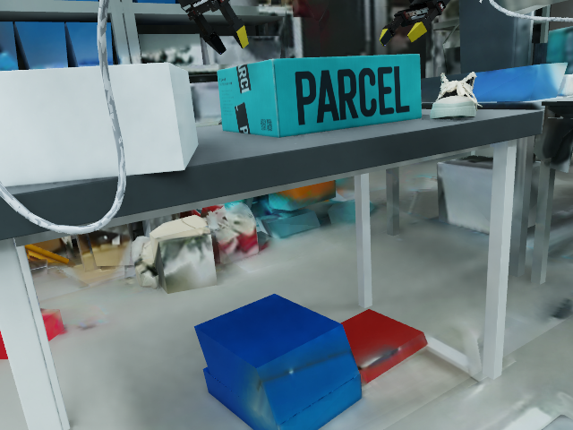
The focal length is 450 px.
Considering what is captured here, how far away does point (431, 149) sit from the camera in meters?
0.894

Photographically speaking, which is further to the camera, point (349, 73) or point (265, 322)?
point (265, 322)

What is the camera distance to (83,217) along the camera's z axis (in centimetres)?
58.7

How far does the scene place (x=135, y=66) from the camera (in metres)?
0.577

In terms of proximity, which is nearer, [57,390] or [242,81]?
[242,81]

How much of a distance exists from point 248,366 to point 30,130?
77.5cm

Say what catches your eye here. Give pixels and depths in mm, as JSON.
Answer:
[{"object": "blue box", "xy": [301, 389], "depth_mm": 1154}, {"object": "teal shoebox", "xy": [293, 82], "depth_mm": 904}]

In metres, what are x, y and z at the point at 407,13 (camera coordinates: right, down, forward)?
(0.288, -0.477, 1.059)

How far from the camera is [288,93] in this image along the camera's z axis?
0.904 meters

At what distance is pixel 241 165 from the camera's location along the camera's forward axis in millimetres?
687

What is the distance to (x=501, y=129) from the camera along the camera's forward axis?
99.9cm

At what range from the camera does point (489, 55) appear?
236.7 cm

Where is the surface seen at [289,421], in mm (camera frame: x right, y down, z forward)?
(8, 511, 1113)

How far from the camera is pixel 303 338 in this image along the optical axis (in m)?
1.221

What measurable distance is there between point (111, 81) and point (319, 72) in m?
0.473

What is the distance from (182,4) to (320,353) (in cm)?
90.1

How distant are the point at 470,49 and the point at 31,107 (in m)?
2.433

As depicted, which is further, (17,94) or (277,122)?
(277,122)
